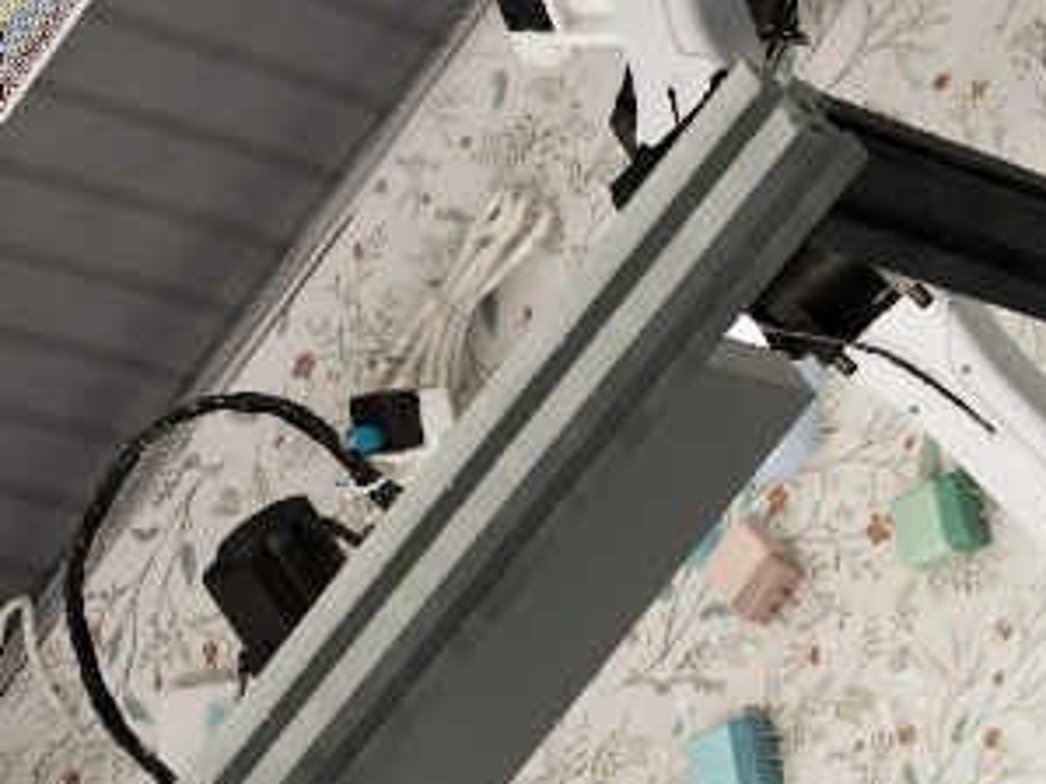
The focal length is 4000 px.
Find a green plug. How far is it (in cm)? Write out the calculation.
Pixel: (963, 530)
Edge pixels: (895, 542), (982, 503)
Size in pixels = sqrt((982 - 895)**2 + (542 - 503)**2) = 95 px
Real size ~ 5.1 cm
Distance from the camera = focal length * real size / size in pixels = 4000 * 5.1 / 95 = 214.7 cm
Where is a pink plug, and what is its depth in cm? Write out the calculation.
Pixel: (750, 547)
Edge pixels: (720, 539), (786, 605)
Size in pixels = sqrt((786 - 720)**2 + (605 - 539)**2) = 93 px
Real size ~ 5.2 cm
Distance from the camera = focal length * real size / size in pixels = 4000 * 5.2 / 93 = 223.7 cm
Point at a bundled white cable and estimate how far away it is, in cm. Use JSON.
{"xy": [432, 323], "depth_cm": 237.5}
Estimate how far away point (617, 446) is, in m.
1.042
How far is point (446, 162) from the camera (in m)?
2.425
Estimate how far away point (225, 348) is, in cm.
254.6
